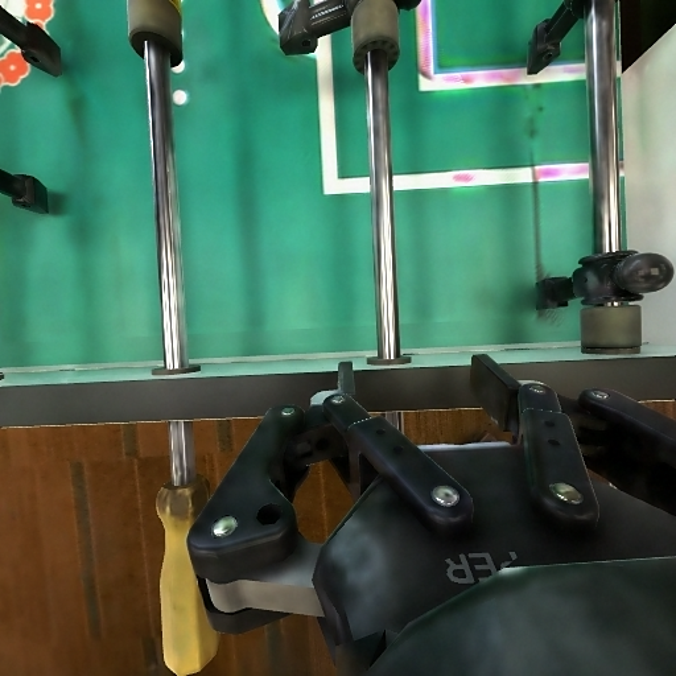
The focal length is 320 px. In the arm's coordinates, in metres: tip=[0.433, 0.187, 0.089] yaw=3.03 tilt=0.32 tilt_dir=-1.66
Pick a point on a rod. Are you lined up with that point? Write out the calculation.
Rod: at (156, 24)
Going straight down, the gripper lands at: (398, 363)
Error right in the image ≈ -0.143 m
Error up in the image ≈ 0.226 m
Image right, in the arm's axes = (cos(yaw), sin(yaw)) = (cos(3.03), sin(3.03)) = (-0.994, 0.111)
Image up, in the arm's axes = (-sin(yaw), cos(yaw)) = (-0.111, -0.994)
Move = error right × image right + error up × image up = -0.143 × (-0.994, 0.111) + 0.226 × (-0.111, -0.994) = (0.117, -0.241) m
New position = tip + move = (0.433, 0.187) + (0.117, -0.241) = (0.550, -0.054) m
Distance to move = √(0.117² + (-0.241)²) = 0.268 m
Lined up (within 0.02 m)? 0.268 ≥ 0.02, so no
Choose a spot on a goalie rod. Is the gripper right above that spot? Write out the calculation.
Goalie rod: at (596, 281)
Going straight down, the gripper lands at: (398, 363)
Error right in the image ≈ 0.131 m
Error up in the image ≈ 0.045 m
Image right, in the arm's axes = (cos(yaw), sin(yaw)) = (cos(3.03), sin(3.03)) = (-0.994, 0.111)
Image up, in the arm's axes = (-sin(yaw), cos(yaw)) = (-0.111, -0.994)
Move = error right × image right + error up × image up = 0.131 × (-0.994, 0.111) + 0.045 × (-0.111, -0.994) = (-0.135, -0.030) m
New position = tip + move = (0.433, 0.187) + (-0.135, -0.030) = (0.298, 0.157) m
Distance to move = √((-0.135)² + (-0.030)²) = 0.138 m
Lined up (within 0.02 m)? 0.138 ≥ 0.02, so no
